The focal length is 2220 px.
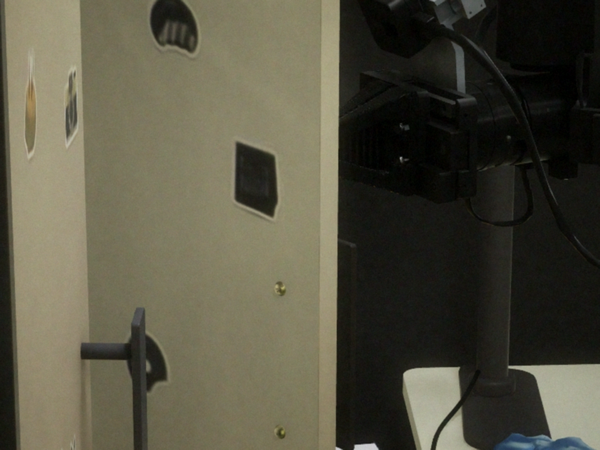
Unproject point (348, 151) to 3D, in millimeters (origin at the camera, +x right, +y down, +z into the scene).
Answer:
(30, -46, 1386)

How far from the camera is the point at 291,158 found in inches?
53.28

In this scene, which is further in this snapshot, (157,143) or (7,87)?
(157,143)

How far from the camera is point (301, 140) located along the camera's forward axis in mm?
1343

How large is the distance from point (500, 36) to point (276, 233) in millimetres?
202

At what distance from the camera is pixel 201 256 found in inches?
56.70

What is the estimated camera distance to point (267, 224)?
1382 mm

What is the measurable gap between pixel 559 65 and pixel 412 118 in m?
0.117

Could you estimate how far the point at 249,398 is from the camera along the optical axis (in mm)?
1430

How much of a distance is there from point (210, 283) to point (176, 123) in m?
0.106

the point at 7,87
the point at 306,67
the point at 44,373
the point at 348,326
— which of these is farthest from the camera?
the point at 348,326

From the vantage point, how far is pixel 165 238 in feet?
4.809

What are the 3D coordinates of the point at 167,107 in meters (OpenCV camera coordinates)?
(-0.086, -0.076, 1.437)

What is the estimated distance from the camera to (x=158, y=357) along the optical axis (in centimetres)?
149.7

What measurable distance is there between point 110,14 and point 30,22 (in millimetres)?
404

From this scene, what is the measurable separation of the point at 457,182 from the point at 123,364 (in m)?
0.293

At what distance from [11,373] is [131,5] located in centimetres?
48.0

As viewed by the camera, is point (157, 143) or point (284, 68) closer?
point (284, 68)

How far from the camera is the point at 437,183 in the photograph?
1378mm

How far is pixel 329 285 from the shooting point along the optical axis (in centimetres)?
136.2

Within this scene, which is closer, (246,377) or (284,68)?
(284,68)

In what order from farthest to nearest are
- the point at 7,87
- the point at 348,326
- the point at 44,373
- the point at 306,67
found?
the point at 348,326, the point at 306,67, the point at 44,373, the point at 7,87

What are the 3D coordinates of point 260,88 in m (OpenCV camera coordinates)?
(-0.024, -0.084, 1.362)
